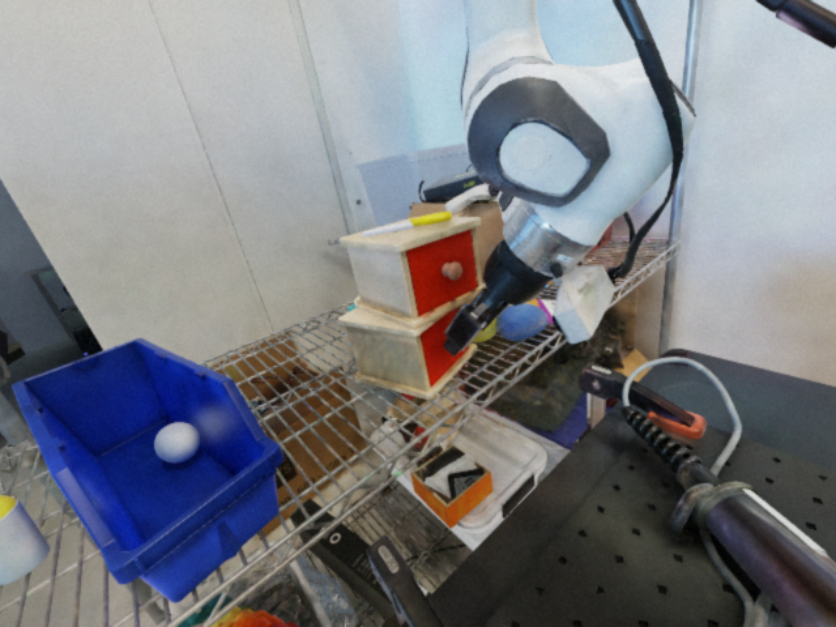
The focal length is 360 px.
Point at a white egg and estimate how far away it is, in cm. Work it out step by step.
Position in the image: (175, 444)
Edge pixels: (176, 422), (176, 462)
Span in the image = 462 - 422 = 40 px
Real span ~ 4.7 cm
Depth = focal length * real span / span in the image = 360 * 4.7 / 40 = 42.3 cm
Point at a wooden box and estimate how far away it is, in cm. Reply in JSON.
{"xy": [401, 273], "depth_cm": 44.0}
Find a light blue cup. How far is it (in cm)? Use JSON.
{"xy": [22, 545], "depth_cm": 34.0}
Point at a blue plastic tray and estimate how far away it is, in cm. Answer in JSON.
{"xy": [124, 486], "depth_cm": 42.9}
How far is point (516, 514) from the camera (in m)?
0.284
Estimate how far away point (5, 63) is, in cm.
87.5
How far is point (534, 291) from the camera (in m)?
0.405
